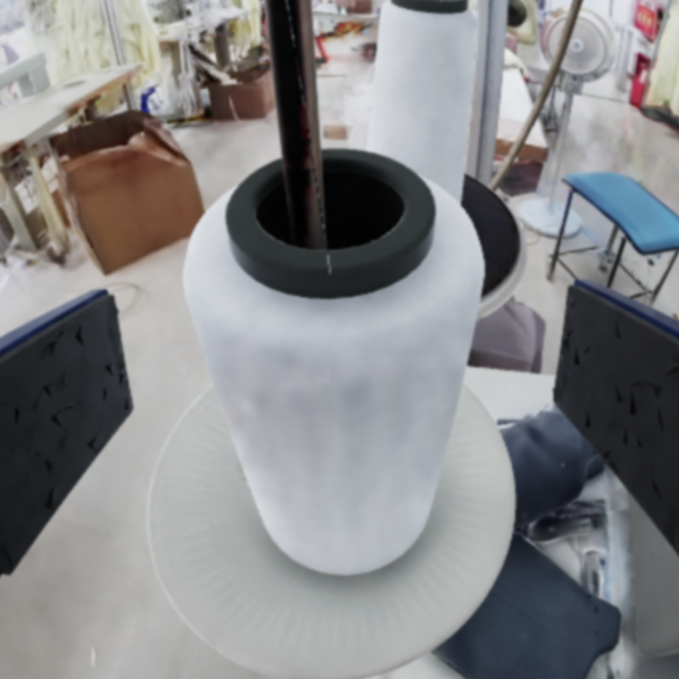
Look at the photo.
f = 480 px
Robot, how far forward along the gripper's pointing direction is the spot at pixel (441, 40) from your fingertips?
(1) 29.8 cm (2) 7.9 cm (3) 15.3 cm
(2)
Robot, how far forward along the gripper's pointing direction is the spot at pixel (414, 53) from your fingertips?
(1) 8.3 cm (2) 15.9 cm
(1)
The spot at pixel (414, 53), left or right of the fingertips, and how much?
(1) left 2.6 cm (2) right 2.6 cm
(2)
Left or right: where is the spot at pixel (441, 40) relative to the jaws?
(1) right (2) left
(1)
The spot at pixel (441, 40): does the gripper go up or down in its camera picture to point straight at it?
(1) up (2) down
(1)
